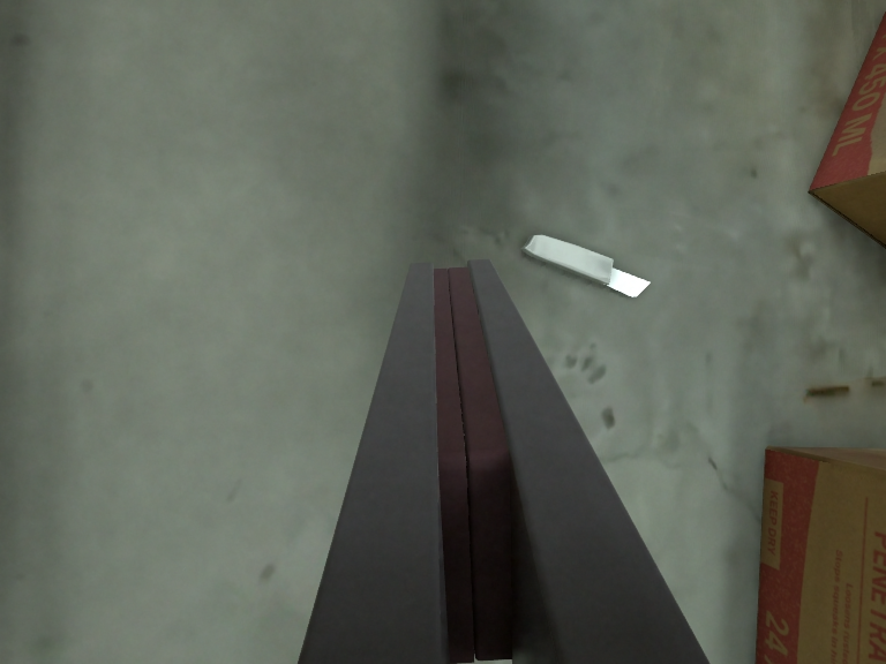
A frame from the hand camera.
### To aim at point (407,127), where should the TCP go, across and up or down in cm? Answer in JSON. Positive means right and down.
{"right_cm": -2.0, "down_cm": -0.8}

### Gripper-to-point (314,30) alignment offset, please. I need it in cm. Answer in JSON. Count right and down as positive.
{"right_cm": -8.7, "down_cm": -7.6}

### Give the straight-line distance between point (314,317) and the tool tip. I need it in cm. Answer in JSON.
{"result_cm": 39.2}

